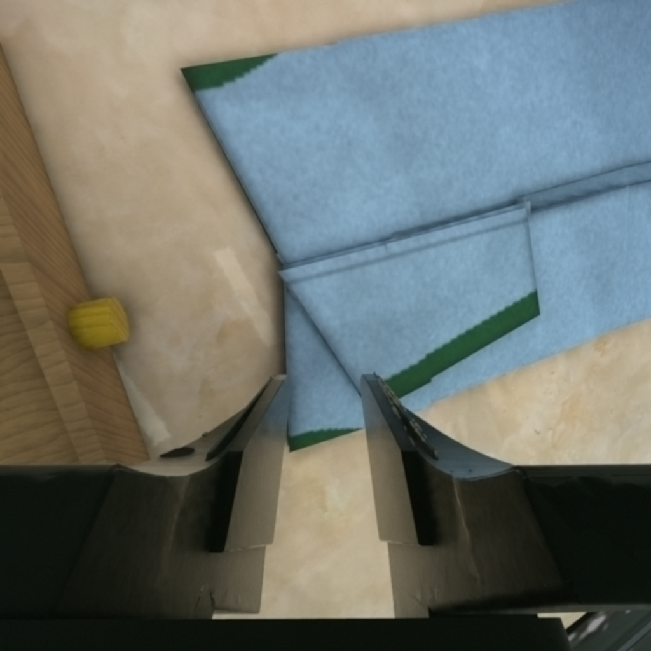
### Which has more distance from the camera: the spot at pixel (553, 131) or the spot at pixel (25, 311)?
spot at pixel (553, 131)

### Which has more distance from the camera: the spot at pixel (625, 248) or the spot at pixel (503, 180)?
spot at pixel (625, 248)

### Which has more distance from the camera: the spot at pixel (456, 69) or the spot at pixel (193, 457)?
spot at pixel (456, 69)

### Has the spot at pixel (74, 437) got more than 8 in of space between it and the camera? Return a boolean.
False

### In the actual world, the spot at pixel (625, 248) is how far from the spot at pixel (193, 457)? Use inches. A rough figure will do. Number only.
10

